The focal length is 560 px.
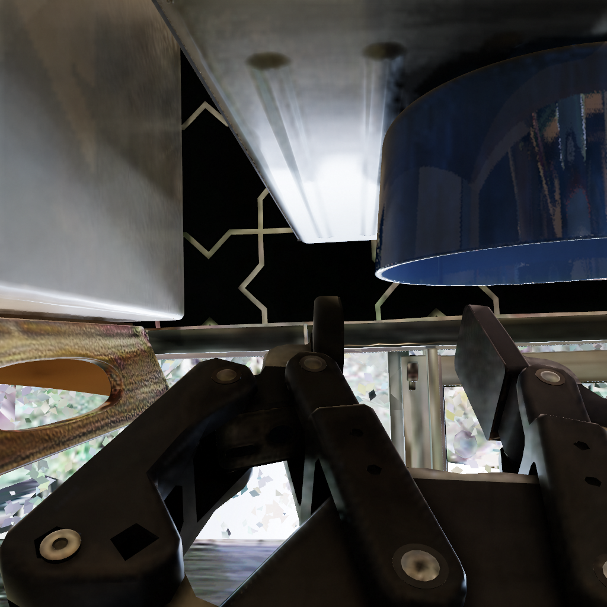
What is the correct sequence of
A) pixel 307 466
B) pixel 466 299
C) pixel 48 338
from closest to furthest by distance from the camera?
pixel 307 466, pixel 48 338, pixel 466 299

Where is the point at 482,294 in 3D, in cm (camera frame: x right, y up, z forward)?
(16.6, 0.9, 52.1)

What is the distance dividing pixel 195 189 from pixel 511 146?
0.459 meters

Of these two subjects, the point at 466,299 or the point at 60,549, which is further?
the point at 466,299

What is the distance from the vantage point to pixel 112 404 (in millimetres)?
352

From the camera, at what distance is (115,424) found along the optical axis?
345 millimetres

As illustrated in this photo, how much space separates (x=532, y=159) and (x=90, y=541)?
11.5cm

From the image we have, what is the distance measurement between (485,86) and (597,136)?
0.094 feet

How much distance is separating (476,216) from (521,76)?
0.111 ft

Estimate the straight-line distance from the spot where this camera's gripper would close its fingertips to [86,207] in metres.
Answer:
0.181

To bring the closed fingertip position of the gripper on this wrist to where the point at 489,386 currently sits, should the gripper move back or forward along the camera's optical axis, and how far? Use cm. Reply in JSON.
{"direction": "back", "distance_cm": 2.8}

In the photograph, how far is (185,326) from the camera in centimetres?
54.7

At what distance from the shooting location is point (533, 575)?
0.079m

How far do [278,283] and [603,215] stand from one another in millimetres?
430

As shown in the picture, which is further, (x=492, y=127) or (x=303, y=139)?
(x=303, y=139)

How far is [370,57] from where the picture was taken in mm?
138

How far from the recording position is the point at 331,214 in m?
0.310

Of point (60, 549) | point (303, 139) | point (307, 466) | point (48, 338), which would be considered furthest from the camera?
point (48, 338)

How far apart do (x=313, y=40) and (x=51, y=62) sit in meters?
0.168

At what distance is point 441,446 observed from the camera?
1.846ft

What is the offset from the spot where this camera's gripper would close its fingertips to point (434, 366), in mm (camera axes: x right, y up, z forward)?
(105, -55, 398)

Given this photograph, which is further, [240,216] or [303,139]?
[240,216]

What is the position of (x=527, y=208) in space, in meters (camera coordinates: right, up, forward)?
(0.050, 0.021, 0.126)

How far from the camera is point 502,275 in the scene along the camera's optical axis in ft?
0.732

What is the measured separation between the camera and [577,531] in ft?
0.256

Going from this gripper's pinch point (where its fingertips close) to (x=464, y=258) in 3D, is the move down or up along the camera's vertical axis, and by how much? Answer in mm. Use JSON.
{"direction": "up", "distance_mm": 26}

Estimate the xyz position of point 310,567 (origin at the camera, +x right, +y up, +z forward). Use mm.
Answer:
(1, -37, 78)
